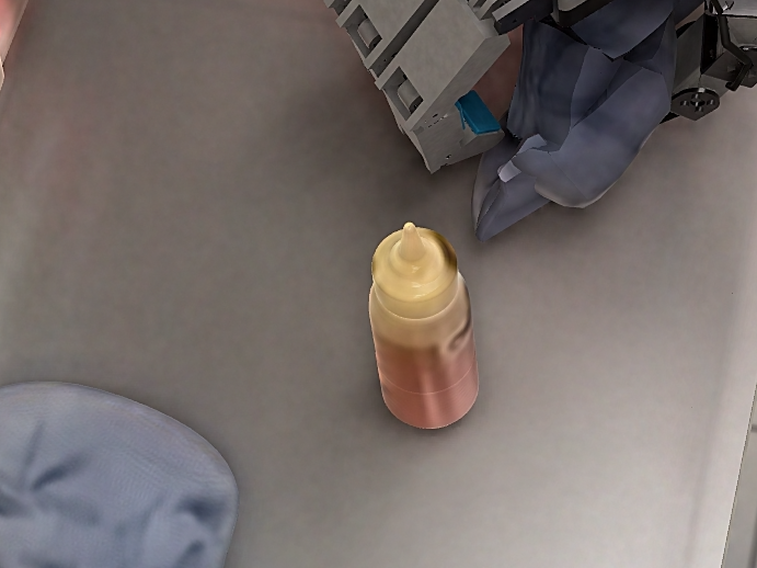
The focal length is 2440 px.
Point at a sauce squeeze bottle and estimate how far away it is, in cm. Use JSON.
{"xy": [420, 373], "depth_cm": 100.2}
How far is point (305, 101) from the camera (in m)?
1.14
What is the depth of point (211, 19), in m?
1.17
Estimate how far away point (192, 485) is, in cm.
102.1
